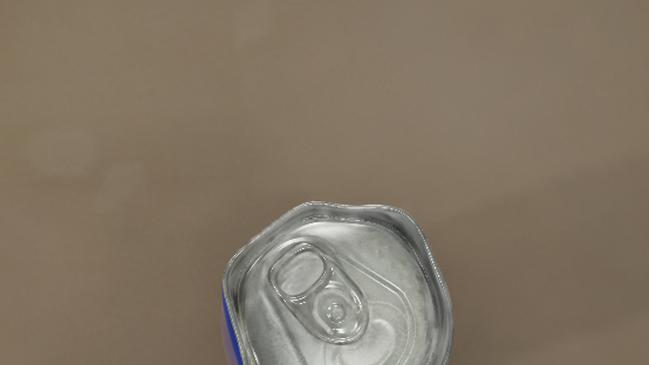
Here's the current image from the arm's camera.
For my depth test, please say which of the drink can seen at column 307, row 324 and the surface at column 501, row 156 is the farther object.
surface at column 501, row 156

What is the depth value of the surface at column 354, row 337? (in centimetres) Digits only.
22.6

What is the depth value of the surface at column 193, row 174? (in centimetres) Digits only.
36.5

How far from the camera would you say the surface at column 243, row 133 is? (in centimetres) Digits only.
36.9

